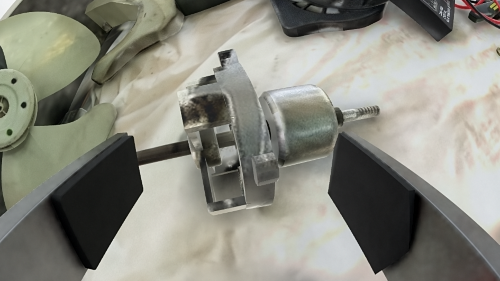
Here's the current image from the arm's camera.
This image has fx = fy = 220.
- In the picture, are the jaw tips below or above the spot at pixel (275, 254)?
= Above.
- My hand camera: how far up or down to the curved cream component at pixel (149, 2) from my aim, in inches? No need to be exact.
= up by 6
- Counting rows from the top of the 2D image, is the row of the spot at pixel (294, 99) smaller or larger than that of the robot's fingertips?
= Smaller.
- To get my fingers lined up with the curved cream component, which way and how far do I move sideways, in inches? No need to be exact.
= left by 5
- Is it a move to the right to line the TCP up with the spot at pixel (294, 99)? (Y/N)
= Y.
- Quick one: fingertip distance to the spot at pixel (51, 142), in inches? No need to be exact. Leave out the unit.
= 11
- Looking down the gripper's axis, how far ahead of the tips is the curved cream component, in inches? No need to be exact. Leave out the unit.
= 11
